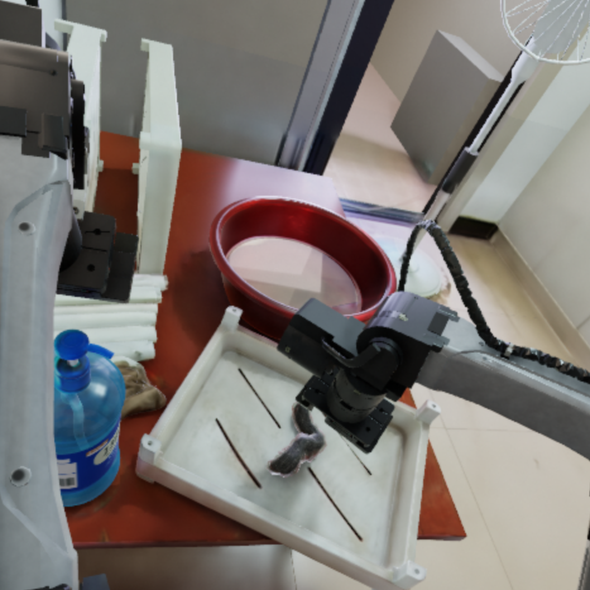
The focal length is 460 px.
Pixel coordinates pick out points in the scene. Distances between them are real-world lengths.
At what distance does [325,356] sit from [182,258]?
0.56 metres

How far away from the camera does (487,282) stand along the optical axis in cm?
224.3

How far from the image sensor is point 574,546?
1349mm

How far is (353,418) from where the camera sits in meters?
0.54

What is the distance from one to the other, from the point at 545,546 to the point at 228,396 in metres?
1.15

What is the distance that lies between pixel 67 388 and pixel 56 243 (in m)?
0.31

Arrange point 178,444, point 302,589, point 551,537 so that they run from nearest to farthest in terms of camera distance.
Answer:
point 178,444, point 302,589, point 551,537

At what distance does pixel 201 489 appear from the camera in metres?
0.57

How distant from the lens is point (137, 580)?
0.94m

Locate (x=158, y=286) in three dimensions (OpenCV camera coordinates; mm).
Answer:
(-250, -14, 833)

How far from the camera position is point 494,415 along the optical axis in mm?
1632

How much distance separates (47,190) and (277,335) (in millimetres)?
689

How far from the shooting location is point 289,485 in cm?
66.5

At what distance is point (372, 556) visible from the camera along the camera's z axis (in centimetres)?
62.7

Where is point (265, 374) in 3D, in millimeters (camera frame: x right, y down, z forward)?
(-52, 139, 793)

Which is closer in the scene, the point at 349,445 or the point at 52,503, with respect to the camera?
the point at 52,503
